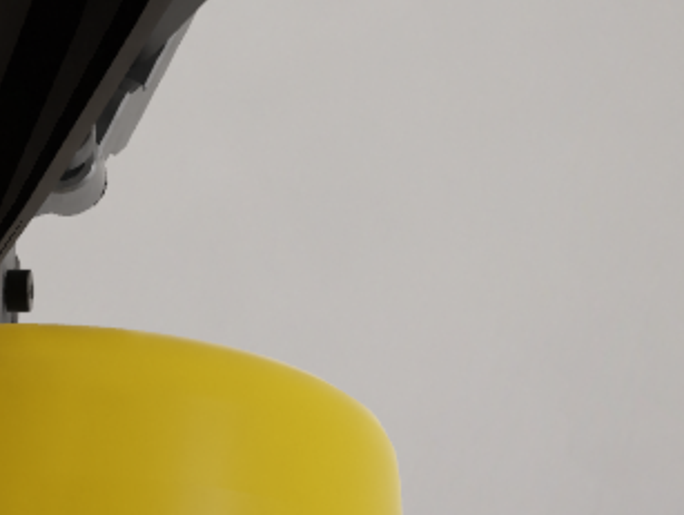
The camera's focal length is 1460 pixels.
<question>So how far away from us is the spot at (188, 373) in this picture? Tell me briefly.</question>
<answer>Looks like 4.3 inches.</answer>
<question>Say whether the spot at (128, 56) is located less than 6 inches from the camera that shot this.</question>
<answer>Yes.</answer>
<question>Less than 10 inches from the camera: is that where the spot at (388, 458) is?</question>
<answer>Yes.</answer>
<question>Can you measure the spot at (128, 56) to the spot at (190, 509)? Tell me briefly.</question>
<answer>1.8 inches</answer>
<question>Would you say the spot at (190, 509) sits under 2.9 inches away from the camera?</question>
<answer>No.</answer>
